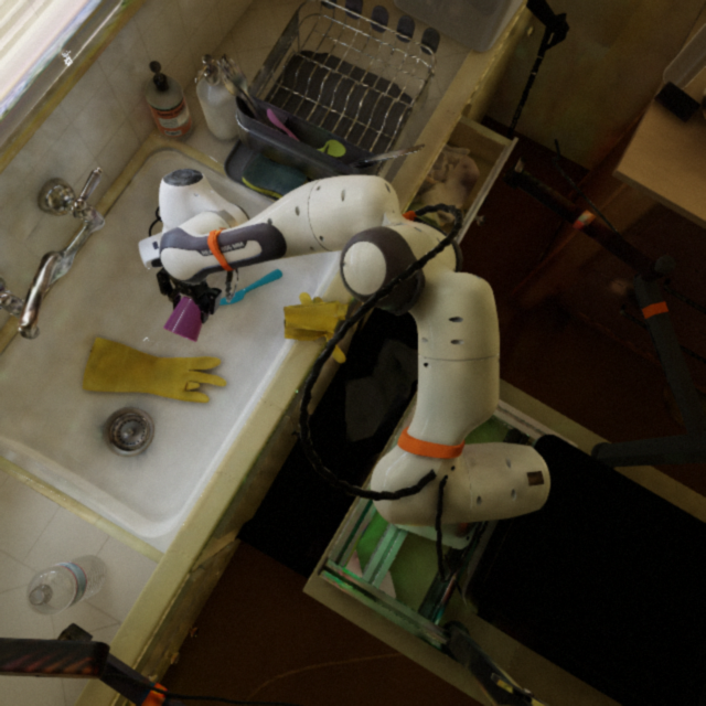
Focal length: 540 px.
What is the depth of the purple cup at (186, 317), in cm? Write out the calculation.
Actual span: about 6.6 cm
Edges: (173, 311), (201, 324)
Span in pixels = sqrt((201 - 173)^2 + (324 - 311)^2) = 31 px
Depth = focal length * actual span / span in pixels = 540 * 6.6 / 31 = 115.0 cm
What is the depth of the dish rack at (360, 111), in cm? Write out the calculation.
Actual span: about 33.7 cm
Edges: (282, 32), (425, 101)
Span in pixels = sqrt((425 - 282)^2 + (101 - 32)^2) = 159 px
Depth = focal length * actual span / span in pixels = 540 * 33.7 / 159 = 114.5 cm
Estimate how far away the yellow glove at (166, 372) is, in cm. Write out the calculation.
Actual span: about 30.9 cm
Edges: (87, 363), (224, 380)
Span in pixels = sqrt((224 - 87)^2 + (380 - 363)^2) = 138 px
Depth = focal length * actual span / span in pixels = 540 * 30.9 / 138 = 120.9 cm
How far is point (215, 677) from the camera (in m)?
1.759
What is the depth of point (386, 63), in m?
1.199
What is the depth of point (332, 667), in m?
1.792
